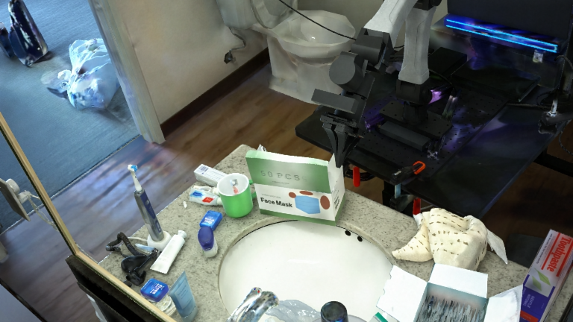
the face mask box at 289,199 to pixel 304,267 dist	0.2 meters
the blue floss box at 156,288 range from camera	1.2 meters
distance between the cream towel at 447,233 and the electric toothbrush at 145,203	0.6 meters
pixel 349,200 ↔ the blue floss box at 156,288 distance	0.5 meters
